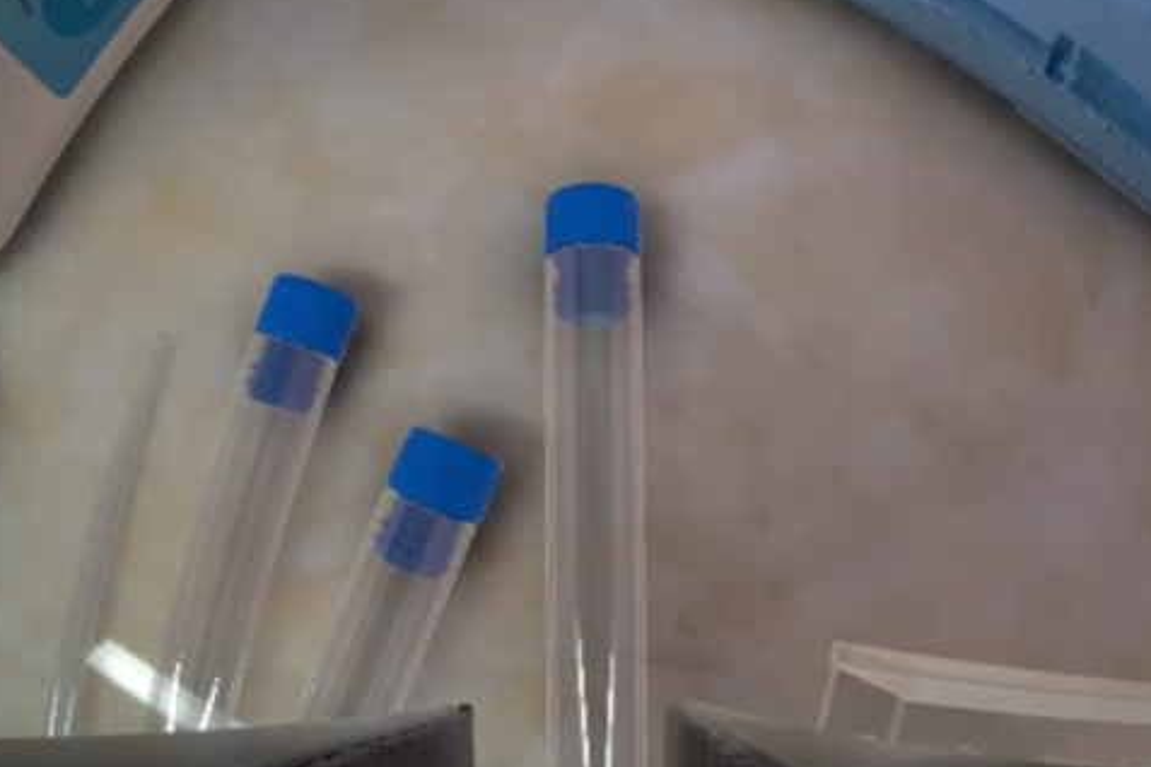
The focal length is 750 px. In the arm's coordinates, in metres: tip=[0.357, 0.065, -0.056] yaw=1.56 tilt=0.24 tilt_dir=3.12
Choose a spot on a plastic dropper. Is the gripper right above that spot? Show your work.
Plastic dropper: pixel (73, 630)
Where the gripper would land: (575, 720)
Offset right in the image ≈ -0.092 m
Offset up in the image ≈ 0.005 m
Image right, in the arm's axes = (cos(yaw), sin(yaw)) = (cos(1.56), sin(1.56)) = (0.011, 1.000)
Image up, in the arm's axes = (-sin(yaw), cos(yaw)) = (-1.000, 0.011)
Move = offset right * image right + offset up * image up = -0.092 * (0.011, 1.000) + 0.005 * (-1.000, 0.011) = (-0.006, -0.092) m
New position = tip + move = (0.357, 0.065) + (-0.006, -0.092) = (0.351, -0.027) m
Distance to move = sqrt((-0.006)^2 + (-0.092)^2) = 0.092 m
Lined up (within 0.02 m)? 0.092 >= 0.02, so no
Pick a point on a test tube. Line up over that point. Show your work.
Test tube: pixel (582, 529)
Where the gripper would land: (575, 720)
Offset right in the image ≈ 0.001 m
Offset up in the image ≈ 0.027 m
Image right, in the arm's axes = (cos(yaw), sin(yaw)) = (cos(1.56), sin(1.56)) = (0.011, 1.000)
Image up, in the arm's axes = (-sin(yaw), cos(yaw)) = (-1.000, 0.011)
Move = offset right * image right + offset up * image up = 0.001 * (0.011, 1.000) + 0.027 * (-1.000, 0.011) = (-0.027, 0.001) m
New position = tip + move = (0.357, 0.065) + (-0.027, 0.001) = (0.330, 0.066) m
Distance to move = sqrt((-0.027)^2 + 0.001^2) = 0.027 m
Lined up to begin with (within 0.02 m)? 0.027 >= 0.02, so no
